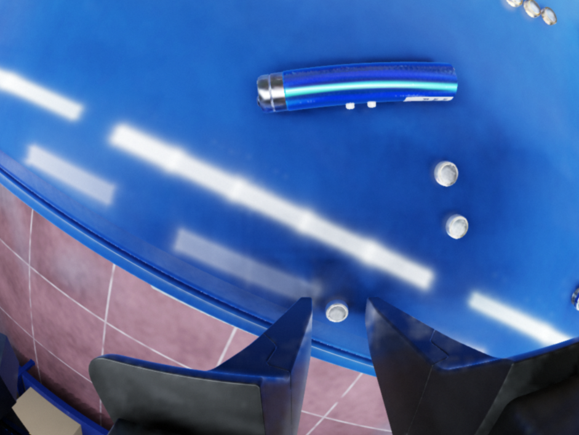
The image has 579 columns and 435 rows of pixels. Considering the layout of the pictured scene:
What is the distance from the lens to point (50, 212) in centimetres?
10.4

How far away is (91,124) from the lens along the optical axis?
95mm

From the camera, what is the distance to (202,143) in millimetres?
95

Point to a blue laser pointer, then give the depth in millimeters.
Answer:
[423,81], 74 millimeters

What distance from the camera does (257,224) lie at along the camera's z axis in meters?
0.101

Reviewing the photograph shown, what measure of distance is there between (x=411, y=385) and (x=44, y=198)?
0.160 meters

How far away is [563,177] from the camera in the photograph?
0.088m

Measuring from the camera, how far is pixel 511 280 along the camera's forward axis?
100 millimetres

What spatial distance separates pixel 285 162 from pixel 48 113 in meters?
0.112

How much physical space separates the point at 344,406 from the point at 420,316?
4.725ft

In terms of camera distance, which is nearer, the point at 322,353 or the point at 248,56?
the point at 248,56

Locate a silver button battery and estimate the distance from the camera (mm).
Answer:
(337,311), 102 mm

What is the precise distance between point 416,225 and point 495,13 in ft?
0.310

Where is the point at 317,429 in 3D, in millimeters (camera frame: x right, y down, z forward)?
(140, 1124, 1266)

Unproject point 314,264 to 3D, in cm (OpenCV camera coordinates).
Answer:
(0.9, 1.7, 10.3)

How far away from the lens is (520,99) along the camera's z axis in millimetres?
83

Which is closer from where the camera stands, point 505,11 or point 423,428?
point 423,428

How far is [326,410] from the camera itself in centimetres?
122.4

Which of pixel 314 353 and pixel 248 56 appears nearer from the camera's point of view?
pixel 248 56
